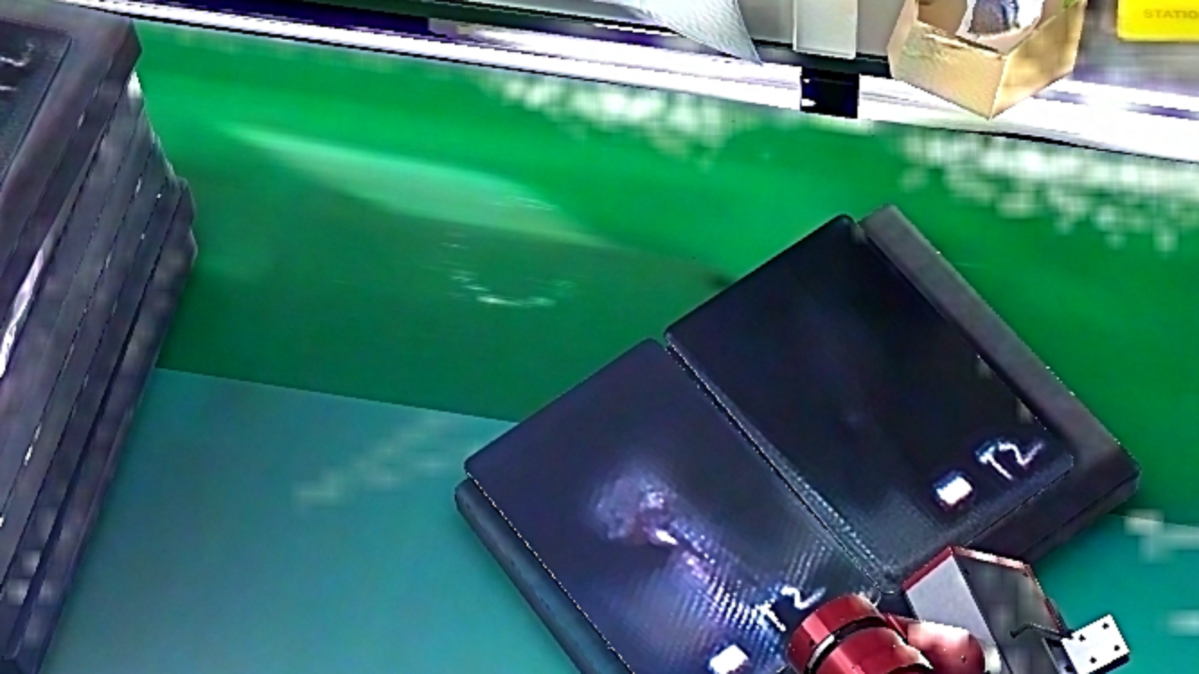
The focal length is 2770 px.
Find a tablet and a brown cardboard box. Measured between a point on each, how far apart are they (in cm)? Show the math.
Tablet: pixel (878, 455), depth ≈ 188.3 cm
Brown cardboard box: pixel (935, 18), depth ≈ 198.3 cm
Difference across the image ≈ 31.1 cm
Depth difference = 198.3 − 188.3 = 10.0 cm
Distance = √(difference across the image² + depth difference²) = √(31.1² + 10.0²) = 32.7 cm
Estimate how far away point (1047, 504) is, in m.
1.868
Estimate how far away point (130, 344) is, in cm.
193.2
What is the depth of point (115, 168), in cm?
185.6
